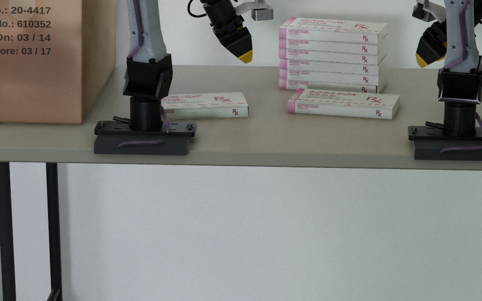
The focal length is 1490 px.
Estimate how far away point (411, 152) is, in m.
2.890
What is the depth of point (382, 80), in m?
3.332
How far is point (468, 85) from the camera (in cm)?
289.6
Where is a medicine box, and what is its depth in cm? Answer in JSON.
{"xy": [371, 110], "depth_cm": 311.0}
